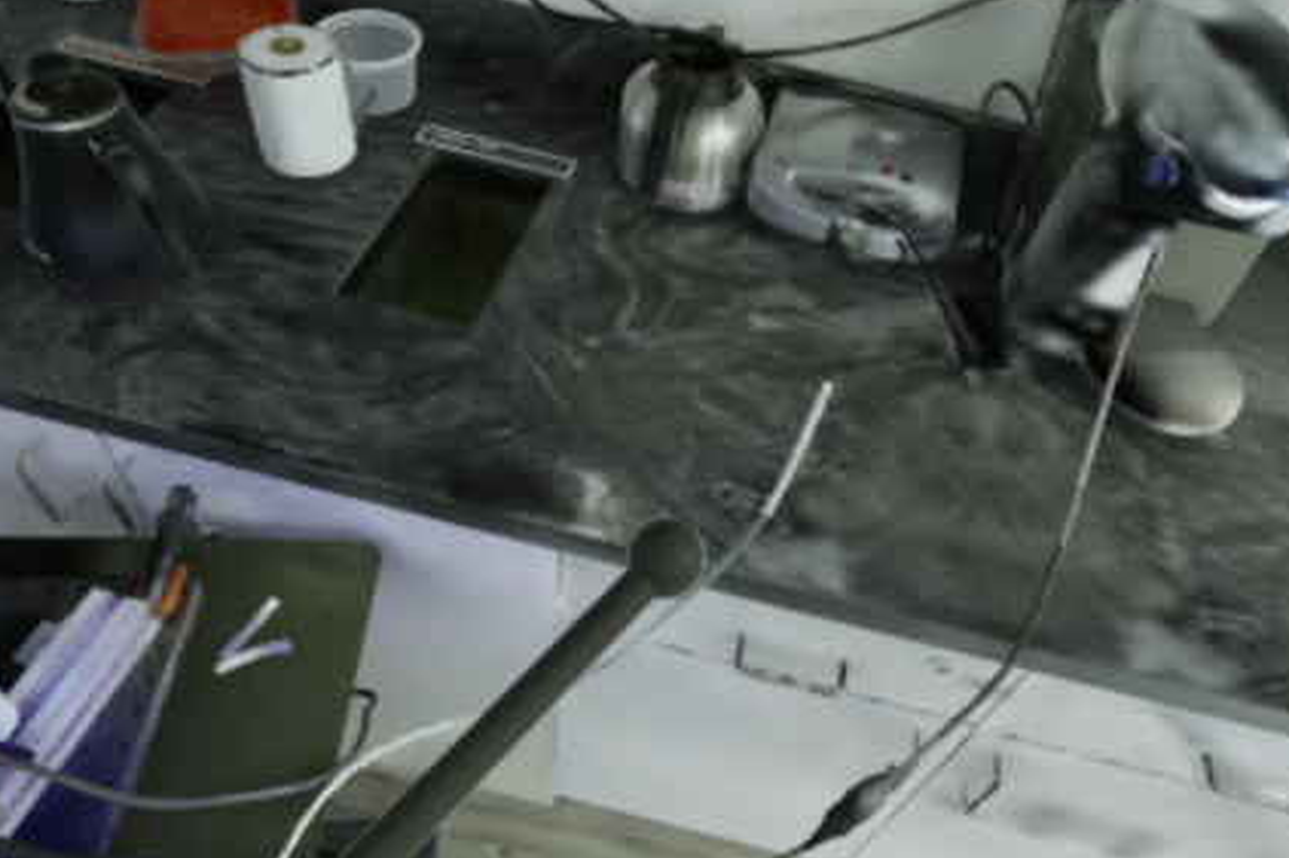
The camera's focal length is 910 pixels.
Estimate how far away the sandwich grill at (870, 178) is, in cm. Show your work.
Actual size: about 22.6 cm
Edges: (757, 150), (955, 199)
Apparent size = sqrt((955 - 757)^2 + (199 - 150)^2) = 204 px
Distance = focal length * actual size / apparent size = 910 * 22.6 / 204 = 100.8 cm
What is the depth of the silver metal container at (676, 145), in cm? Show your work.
Actual size: about 16.4 cm
Edges: (677, 213), (699, 70)
Apparent size = sqrt((699 - 677)^2 + (213 - 70)^2) = 145 px
Distance = focal length * actual size / apparent size = 910 * 16.4 / 145 = 102.9 cm
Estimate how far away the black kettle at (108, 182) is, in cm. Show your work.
Actual size: about 15.5 cm
Edges: (96, 122), (130, 289)
Apparent size = sqrt((130 - 96)^2 + (289 - 122)^2) = 170 px
Distance = focal length * actual size / apparent size = 910 * 15.5 / 170 = 83.0 cm
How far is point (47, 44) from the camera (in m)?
1.057
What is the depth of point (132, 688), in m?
0.706
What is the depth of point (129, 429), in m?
0.756
